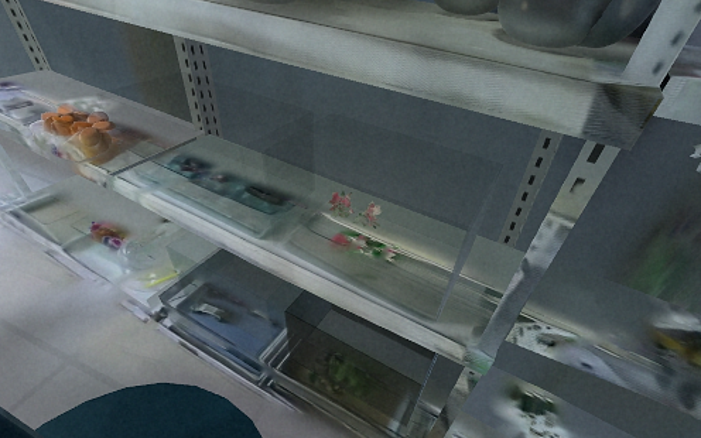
depth reading for the clear glass tank at (202, 149) = 26.2 inches.
farther from lens, the spot at pixel (211, 424) or the spot at pixel (120, 240) = The spot at pixel (120, 240).
sensor-to-spot at pixel (106, 140) distance = 37.2 inches.
the spot at pixel (102, 424) camera range = 26.1 inches.
the spot at pixel (236, 437) distance to camera = 25.7 inches.
larger camera distance the spot at pixel (615, 14) or the spot at pixel (142, 407) = The spot at pixel (142, 407).
